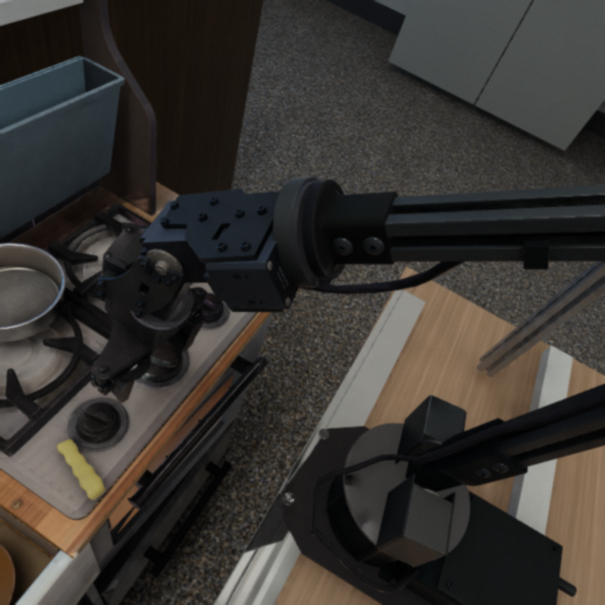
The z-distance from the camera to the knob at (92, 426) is 40 cm.
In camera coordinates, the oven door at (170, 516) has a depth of 76 cm.
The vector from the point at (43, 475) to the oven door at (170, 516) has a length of 42 cm.
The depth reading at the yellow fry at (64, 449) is 39 cm.
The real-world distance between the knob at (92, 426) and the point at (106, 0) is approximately 39 cm.
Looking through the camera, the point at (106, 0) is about 45 cm away.
